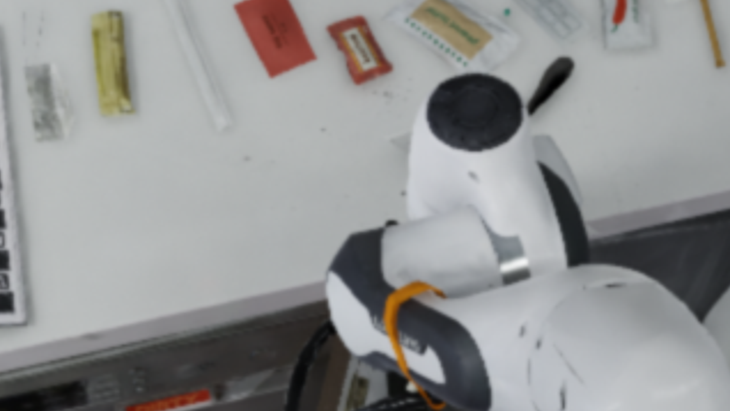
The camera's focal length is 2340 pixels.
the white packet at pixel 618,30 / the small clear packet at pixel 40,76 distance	0.5 meters.
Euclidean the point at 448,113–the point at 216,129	0.5 meters.
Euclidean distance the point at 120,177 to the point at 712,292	0.7 meters.
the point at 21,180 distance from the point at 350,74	0.3 meters.
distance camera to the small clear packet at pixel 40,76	2.1 meters.
